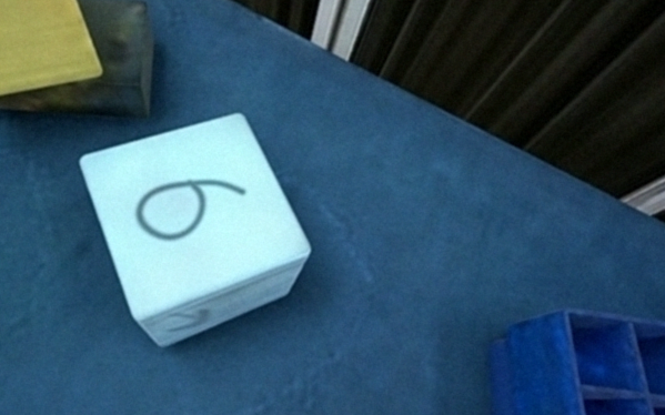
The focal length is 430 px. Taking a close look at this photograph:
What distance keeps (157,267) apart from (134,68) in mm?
136

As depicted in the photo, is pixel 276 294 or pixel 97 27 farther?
pixel 97 27

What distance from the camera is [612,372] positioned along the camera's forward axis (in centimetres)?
19.7

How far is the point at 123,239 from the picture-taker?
0.487ft

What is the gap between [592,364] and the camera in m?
0.21

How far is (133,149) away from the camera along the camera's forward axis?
6.48 inches

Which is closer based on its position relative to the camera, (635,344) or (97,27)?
(635,344)

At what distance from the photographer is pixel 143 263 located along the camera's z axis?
0.481 ft

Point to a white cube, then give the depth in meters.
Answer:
(188, 219), 0.158 meters

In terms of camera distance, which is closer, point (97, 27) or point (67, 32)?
point (67, 32)

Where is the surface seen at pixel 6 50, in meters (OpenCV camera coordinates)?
(-0.151, -0.072, 0.184)

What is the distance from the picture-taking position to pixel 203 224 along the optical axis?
0.519ft

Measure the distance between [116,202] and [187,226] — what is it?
2.8 centimetres

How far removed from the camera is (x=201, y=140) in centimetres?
17.4

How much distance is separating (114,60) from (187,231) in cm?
13.2

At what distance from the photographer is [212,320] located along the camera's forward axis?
0.19 m

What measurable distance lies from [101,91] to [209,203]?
4.71 inches

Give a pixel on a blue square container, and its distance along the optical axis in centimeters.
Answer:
[603, 414], 19.8 centimeters

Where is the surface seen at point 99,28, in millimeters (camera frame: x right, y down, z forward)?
(-134, -101, 234)
